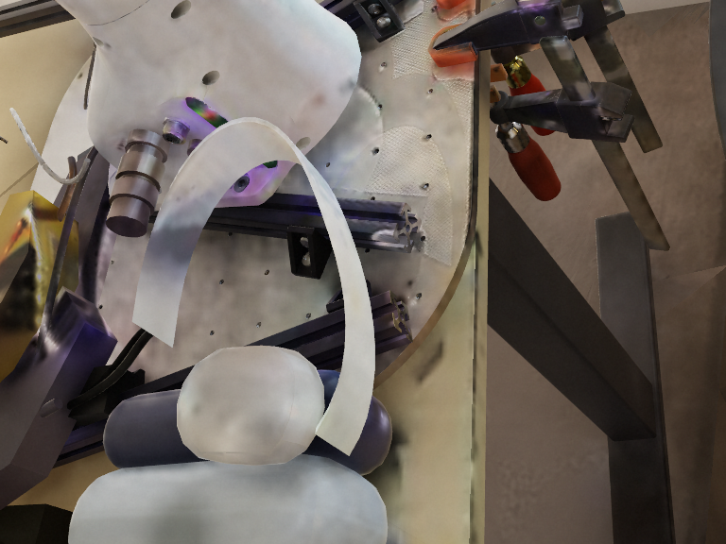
Operator: Relative to the camera, is the spot at pixel [404, 453] farther off than the spot at pixel [246, 501]? (Y/N)
Robot: Y
Operator: what's the real distance the spot at pixel [404, 453] to the headset at pixel [202, 455]
Round it. Tell me briefly.
Robot: Roughly 12 cm.
Operator: Estimate depth: the headset at pixel [202, 455]. Round it. Tell me briefly.
Robot: Around 40 cm.
Operator: is the spot at pixel [299, 420] behind the spot at pixel [682, 413] depth-wise
(Y/N)
Robot: N
Operator: What distance is there between the spot at pixel [24, 104] and the spot at pixel [246, 501]? Round it. Answer in a sentence.
Robot: They're about 66 cm apart.
Operator: Camera-to-spot at pixel [71, 404] range? Round it. Answer in a sentence.
Robot: I'd say 55 cm.
